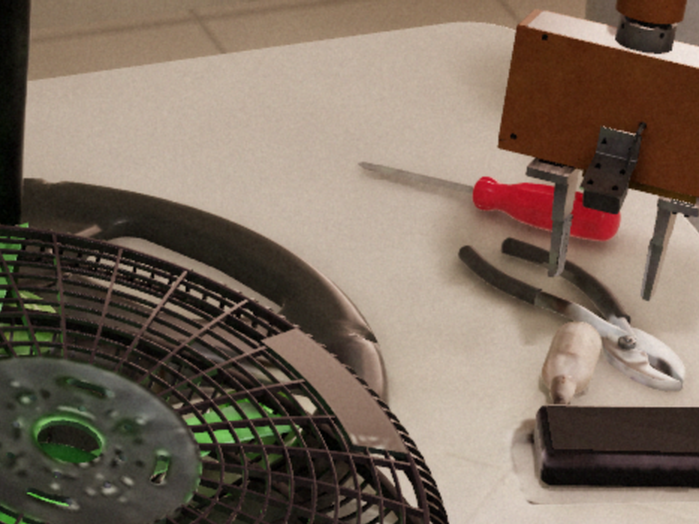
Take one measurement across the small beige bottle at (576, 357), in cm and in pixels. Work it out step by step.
Physical size: about 3.2 cm
Opposite edges: (549, 349), (595, 364)
Size in pixels = sqrt((595 - 549)^2 + (364 - 349)^2) = 48 px
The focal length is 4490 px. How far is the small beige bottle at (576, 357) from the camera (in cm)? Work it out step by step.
Depth = focal length * physical size / size in pixels = 4490 * 3.2 / 48 = 299.3 cm
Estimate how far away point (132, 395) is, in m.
2.624
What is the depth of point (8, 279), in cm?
268.7
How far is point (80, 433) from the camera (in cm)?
278.3
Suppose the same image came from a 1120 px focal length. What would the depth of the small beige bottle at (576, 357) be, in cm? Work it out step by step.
Depth = focal length * physical size / size in pixels = 1120 * 3.2 / 48 = 74.7 cm
